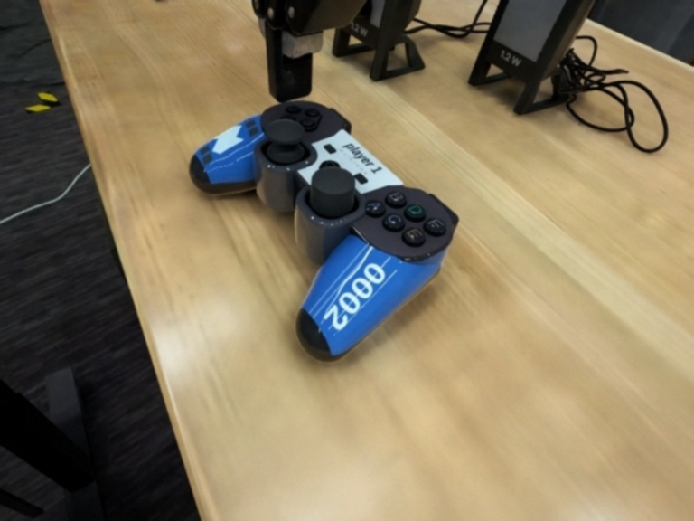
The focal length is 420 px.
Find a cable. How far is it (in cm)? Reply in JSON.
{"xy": [634, 144], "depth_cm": 32.8}
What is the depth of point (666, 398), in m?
0.19
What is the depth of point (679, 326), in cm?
21.5
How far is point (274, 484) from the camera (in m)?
0.15
